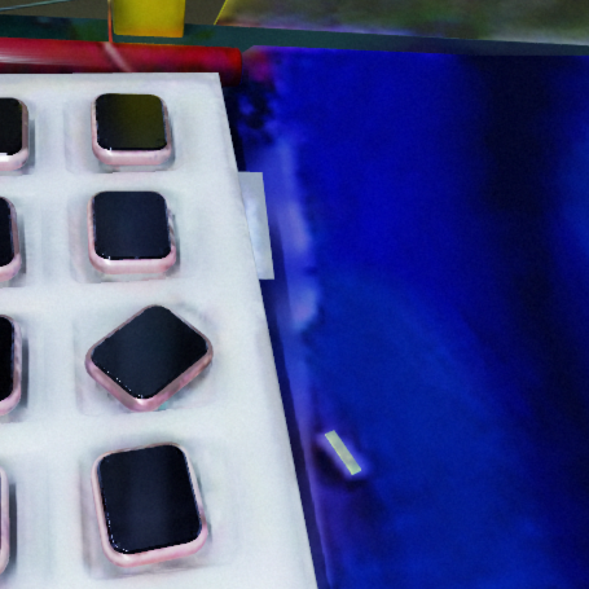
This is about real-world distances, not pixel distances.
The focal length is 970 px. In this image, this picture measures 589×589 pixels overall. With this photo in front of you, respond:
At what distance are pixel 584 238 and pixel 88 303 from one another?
0.914 ft

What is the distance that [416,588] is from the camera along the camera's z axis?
0.39 m

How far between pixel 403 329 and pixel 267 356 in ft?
0.33

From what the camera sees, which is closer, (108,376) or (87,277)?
(108,376)

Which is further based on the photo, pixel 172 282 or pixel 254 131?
pixel 254 131

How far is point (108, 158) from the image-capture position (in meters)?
0.45

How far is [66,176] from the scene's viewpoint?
1.451 feet

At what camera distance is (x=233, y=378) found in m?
0.38

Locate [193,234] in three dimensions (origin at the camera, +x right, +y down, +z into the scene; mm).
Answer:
(-45, -26, 431)

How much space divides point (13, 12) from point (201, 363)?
144.0cm

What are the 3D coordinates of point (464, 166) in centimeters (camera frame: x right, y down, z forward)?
(9.7, -7.3, 55.2)

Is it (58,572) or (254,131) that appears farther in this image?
(254,131)

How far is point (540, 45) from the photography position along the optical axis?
0.64 metres

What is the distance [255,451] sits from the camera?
365mm

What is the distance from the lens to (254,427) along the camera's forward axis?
1.217ft

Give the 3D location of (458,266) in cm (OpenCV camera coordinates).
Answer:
(8.5, -1.5, 50.2)

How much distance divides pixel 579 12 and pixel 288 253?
0.33 m

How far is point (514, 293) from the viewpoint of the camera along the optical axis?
1.626ft

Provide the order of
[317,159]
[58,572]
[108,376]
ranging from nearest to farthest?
1. [58,572]
2. [108,376]
3. [317,159]

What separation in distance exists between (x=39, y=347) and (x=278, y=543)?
12.5 cm

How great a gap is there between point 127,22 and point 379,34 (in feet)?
0.52

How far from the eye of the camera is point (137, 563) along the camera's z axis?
330mm

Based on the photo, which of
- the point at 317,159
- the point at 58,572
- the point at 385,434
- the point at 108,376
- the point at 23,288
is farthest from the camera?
the point at 317,159
